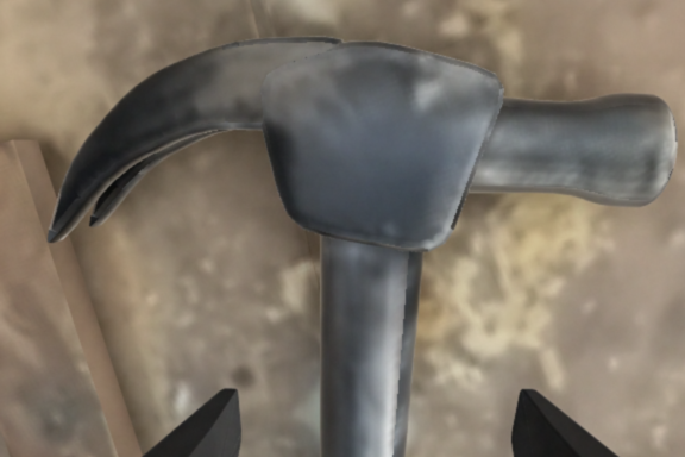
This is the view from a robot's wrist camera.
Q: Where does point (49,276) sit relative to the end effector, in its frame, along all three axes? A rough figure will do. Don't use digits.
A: seven centimetres left, two centimetres up, one centimetre forward
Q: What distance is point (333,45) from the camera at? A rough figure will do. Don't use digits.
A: nine centimetres
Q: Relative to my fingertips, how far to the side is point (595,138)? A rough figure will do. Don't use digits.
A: four centimetres right
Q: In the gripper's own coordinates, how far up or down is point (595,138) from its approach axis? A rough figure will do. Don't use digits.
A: six centimetres up
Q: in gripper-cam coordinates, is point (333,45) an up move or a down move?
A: up
